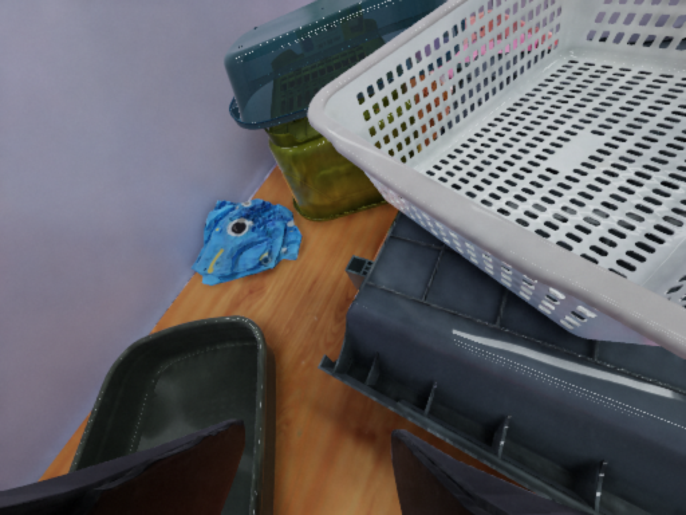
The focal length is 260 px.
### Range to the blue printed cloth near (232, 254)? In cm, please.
49.8 centimetres.

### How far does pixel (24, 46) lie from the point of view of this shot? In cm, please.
30.9 centimetres.

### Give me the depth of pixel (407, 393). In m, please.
0.240 metres.

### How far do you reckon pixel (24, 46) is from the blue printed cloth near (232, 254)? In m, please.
0.350 metres.

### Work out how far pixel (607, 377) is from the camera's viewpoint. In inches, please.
5.7 inches.

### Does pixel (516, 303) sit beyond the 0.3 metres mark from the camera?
No.

